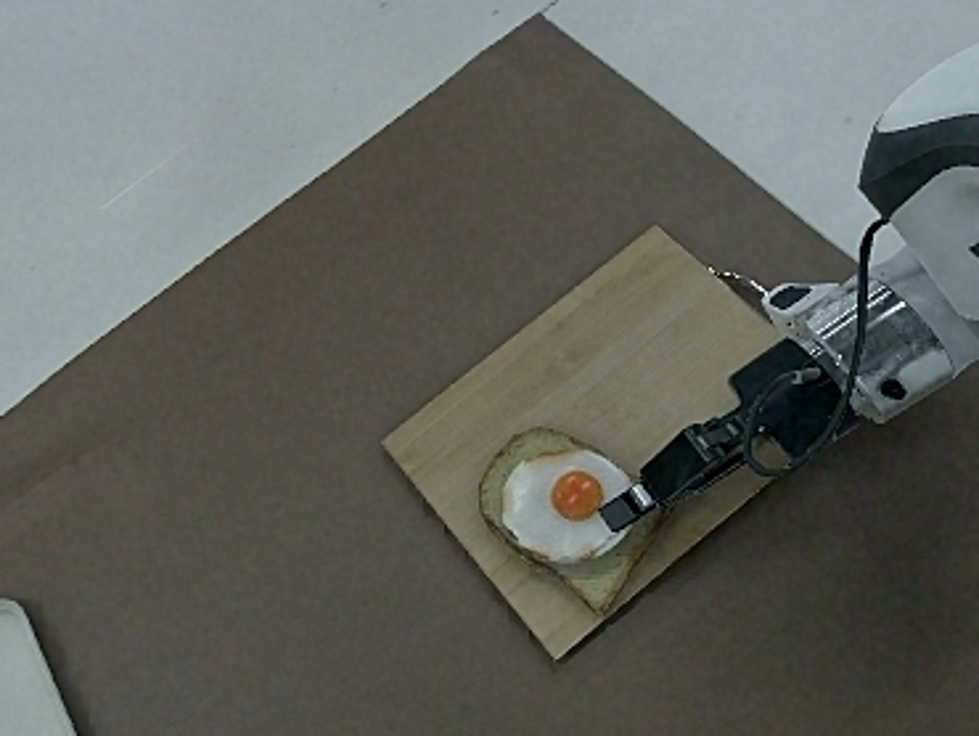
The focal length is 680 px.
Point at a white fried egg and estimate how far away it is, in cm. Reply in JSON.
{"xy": [562, 493], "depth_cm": 52.2}
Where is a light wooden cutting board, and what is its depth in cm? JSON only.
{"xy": [649, 313], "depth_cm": 61.2}
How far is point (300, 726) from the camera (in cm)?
56.4
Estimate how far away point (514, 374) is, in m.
0.615
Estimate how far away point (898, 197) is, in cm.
33.5
